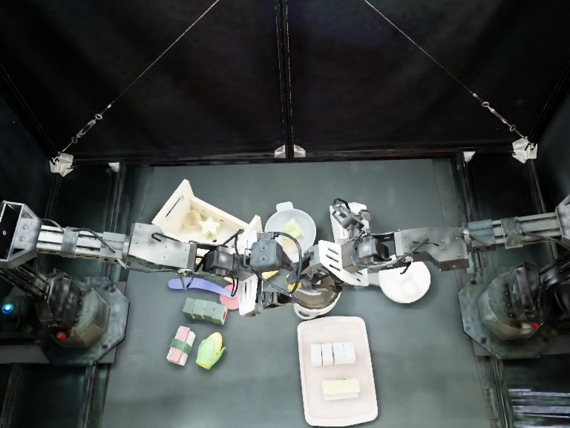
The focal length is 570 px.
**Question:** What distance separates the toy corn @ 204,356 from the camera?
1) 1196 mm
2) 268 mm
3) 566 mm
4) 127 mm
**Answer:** 1

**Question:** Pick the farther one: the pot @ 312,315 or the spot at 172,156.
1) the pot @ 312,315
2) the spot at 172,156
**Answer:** 2

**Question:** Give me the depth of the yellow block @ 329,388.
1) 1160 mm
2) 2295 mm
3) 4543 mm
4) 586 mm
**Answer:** 1

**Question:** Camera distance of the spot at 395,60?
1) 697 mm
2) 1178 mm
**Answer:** 2

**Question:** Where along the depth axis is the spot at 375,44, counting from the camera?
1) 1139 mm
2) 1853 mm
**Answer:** 1

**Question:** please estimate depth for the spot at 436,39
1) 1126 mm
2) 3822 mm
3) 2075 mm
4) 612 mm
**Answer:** 1

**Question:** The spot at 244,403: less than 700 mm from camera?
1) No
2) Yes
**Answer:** 1

